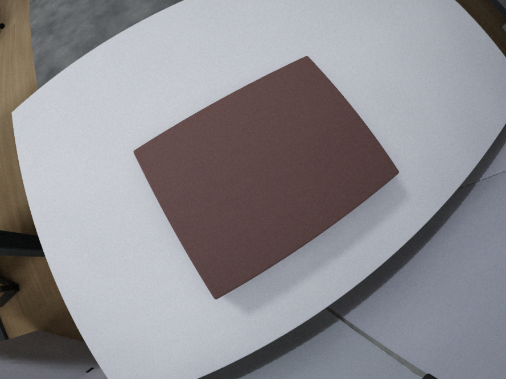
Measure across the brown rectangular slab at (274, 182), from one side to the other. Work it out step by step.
Physical size ≈ 22.3 cm
Edge pixels: (222, 97), (310, 241)
Size in the image = √((310 - 222)² + (241 - 97)²) = 169 px
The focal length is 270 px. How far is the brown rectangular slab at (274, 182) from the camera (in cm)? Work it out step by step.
Distance = focal length · physical size / size in the image = 270 · 22.3 / 169 = 35.6 cm
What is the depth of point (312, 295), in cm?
33.1
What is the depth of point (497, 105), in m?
0.385
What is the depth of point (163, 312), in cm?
33.7
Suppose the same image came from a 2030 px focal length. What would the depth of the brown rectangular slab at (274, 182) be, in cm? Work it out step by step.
Distance = focal length · physical size / size in the image = 2030 · 22.3 / 169 = 267.9 cm
